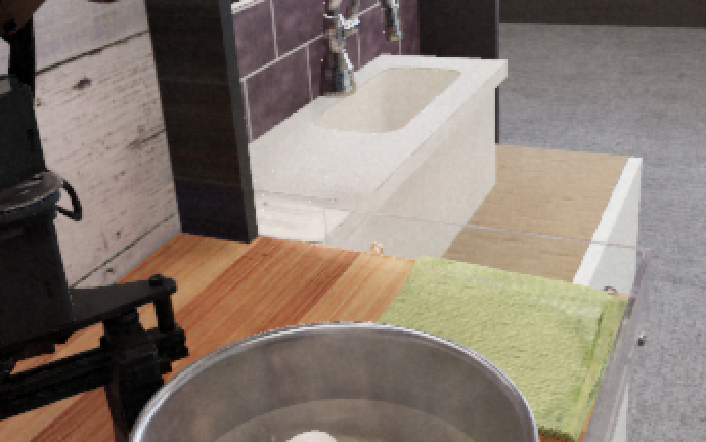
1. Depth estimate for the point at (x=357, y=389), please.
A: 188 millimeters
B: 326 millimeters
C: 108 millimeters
B: 326 millimeters
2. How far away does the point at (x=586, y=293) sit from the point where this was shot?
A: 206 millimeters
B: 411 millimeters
B: 411 millimeters
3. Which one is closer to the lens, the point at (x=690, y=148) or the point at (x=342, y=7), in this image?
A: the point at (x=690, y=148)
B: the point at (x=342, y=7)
B: the point at (x=342, y=7)
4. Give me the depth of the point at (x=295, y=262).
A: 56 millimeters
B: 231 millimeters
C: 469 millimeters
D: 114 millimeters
C: 469 millimeters
